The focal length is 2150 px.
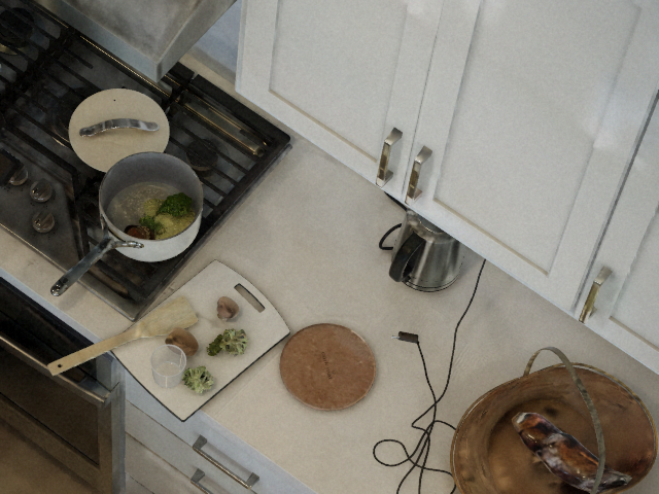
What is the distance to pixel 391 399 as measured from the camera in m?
4.14

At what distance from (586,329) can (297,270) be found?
58.5 cm

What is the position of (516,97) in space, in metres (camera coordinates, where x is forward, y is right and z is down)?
(3.304, 0.288, -0.231)

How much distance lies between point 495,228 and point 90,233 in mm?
1001

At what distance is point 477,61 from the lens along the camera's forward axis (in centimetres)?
329.9

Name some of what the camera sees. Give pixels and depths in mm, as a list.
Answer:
- white saucepan (127, 190): 4245 mm
- brown round trivet (331, 359): 4158 mm
- hob grate (42, 69): 4381 mm

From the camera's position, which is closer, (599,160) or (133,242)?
(599,160)

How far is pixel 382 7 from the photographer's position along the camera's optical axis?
335.4 cm

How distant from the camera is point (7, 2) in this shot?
4.53 m

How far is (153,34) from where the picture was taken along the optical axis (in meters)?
3.48

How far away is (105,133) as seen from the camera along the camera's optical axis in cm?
430.5

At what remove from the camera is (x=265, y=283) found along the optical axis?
423.7cm

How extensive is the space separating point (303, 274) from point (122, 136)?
46.0cm

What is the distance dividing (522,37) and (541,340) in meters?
1.17

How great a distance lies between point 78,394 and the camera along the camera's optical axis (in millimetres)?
4366

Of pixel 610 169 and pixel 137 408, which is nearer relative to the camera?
pixel 610 169

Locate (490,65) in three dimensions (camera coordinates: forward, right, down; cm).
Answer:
(328.5, 24.7, -27.8)

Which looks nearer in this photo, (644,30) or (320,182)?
(644,30)
